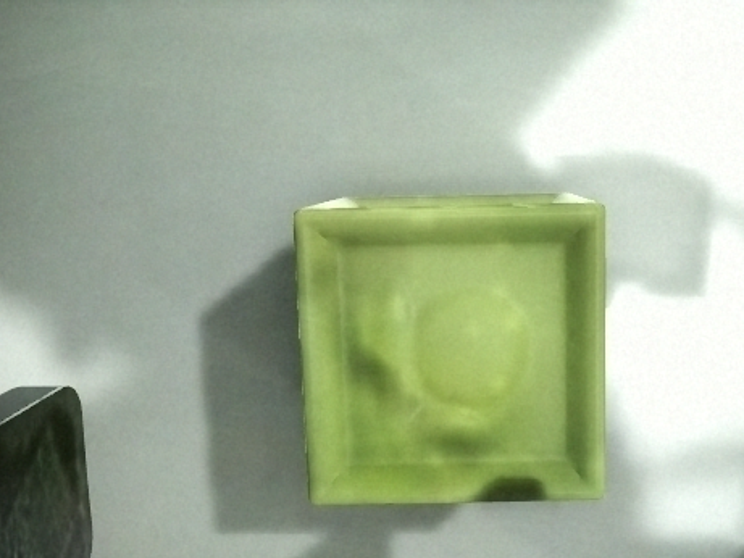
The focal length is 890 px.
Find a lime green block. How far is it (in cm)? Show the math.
Location: (512, 370)
Edges: (300, 352), (604, 345)
Apparent span = √((604 - 300)² + (352 - 345)²) = 304 px
Actual span ≈ 5.3 cm
Depth = focal length × actual span / apparent span = 890 × 5.3 / 304 = 15.5 cm
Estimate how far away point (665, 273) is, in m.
0.21
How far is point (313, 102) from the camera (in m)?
0.20
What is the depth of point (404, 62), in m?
0.20
